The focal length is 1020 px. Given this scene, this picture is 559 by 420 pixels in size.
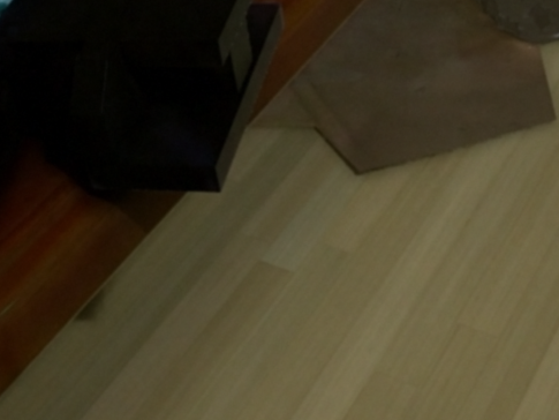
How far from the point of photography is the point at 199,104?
0.355 m

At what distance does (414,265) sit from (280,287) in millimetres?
69

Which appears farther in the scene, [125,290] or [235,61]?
[125,290]

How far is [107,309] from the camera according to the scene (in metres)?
0.525

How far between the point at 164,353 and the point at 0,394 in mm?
169

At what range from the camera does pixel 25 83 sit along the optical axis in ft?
1.160

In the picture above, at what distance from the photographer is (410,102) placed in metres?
0.620

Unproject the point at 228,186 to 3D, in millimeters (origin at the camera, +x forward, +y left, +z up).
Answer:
(585, 29, 14)

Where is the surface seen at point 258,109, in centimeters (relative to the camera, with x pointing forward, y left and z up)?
(42.9, 0.9, 4.2)

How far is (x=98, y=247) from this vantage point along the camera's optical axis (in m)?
0.358

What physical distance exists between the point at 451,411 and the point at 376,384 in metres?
0.036

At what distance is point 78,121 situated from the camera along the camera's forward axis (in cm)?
32.7

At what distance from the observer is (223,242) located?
0.552 m

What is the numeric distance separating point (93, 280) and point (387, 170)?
0.848 feet

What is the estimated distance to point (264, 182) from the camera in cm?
58.4
